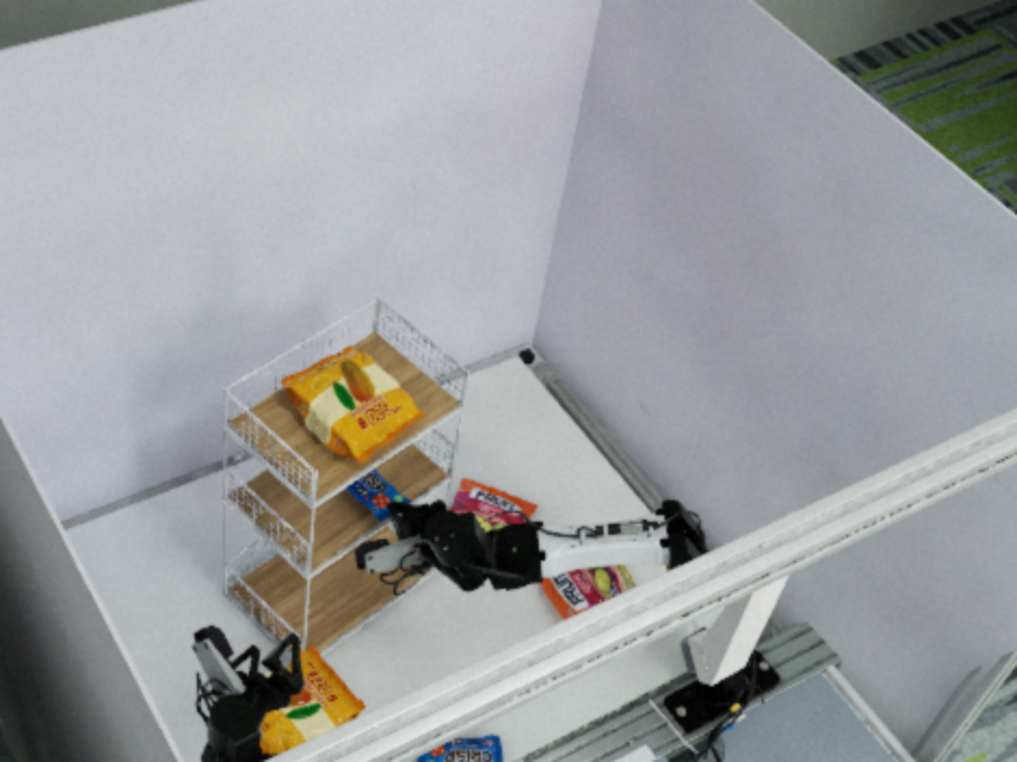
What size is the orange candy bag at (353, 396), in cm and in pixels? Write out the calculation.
Actual size ~ 14.3 cm
Opposite edges: (309, 430), (386, 372)
Size in the image = sqrt((386 - 309)**2 + (430 - 372)**2) = 96 px
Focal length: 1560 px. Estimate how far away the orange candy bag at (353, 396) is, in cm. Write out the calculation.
Distance = focal length * actual size / size in the image = 1560 * 14.3 / 96 = 232.4 cm
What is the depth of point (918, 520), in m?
2.30
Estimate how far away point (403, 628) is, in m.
2.54
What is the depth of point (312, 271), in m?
2.50
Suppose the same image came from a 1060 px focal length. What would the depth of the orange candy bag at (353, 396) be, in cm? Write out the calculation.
Distance = focal length * actual size / size in the image = 1060 * 14.3 / 96 = 157.9 cm
